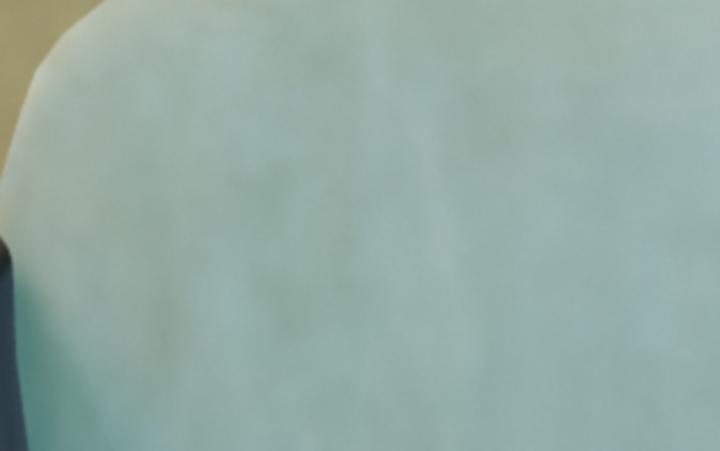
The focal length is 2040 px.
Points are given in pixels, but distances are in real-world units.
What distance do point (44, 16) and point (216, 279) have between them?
103 mm

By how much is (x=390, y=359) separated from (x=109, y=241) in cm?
1.7

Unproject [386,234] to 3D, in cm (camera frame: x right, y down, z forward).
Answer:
(0.1, 0.0, 8.5)

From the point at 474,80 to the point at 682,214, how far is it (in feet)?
0.034

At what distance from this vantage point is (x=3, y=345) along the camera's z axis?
0.346 feet

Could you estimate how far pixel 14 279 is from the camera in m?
0.107

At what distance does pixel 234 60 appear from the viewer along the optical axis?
8.9 cm

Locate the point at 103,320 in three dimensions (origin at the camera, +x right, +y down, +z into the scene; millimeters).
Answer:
(-12, 4, 96)

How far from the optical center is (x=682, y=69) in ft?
0.264

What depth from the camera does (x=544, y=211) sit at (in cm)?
8.2

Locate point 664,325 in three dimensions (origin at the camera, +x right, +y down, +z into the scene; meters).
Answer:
(0.012, 0.004, 0.080)

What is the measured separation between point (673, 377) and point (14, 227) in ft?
0.131

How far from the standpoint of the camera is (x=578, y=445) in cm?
8.2

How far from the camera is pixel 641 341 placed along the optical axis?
0.081 meters

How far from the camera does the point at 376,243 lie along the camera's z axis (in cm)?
8.5

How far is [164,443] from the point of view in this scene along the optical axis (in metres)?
0.093
